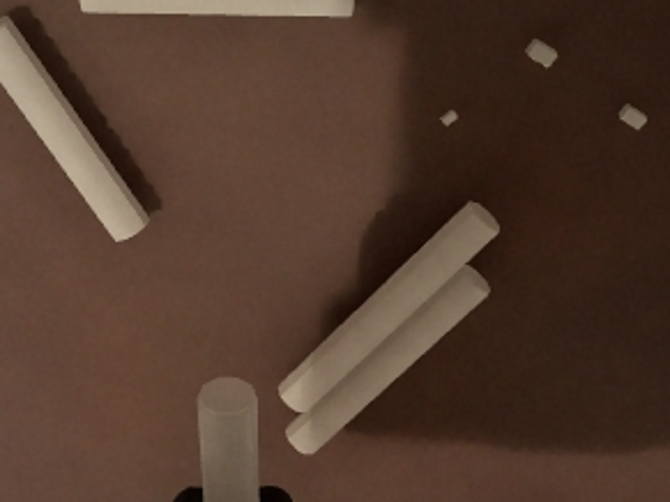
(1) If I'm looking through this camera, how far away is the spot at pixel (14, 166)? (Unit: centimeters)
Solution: 12.9 cm
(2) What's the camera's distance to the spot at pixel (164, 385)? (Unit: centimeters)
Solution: 14.6 cm
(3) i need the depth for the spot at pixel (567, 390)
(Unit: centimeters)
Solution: 14.8 cm
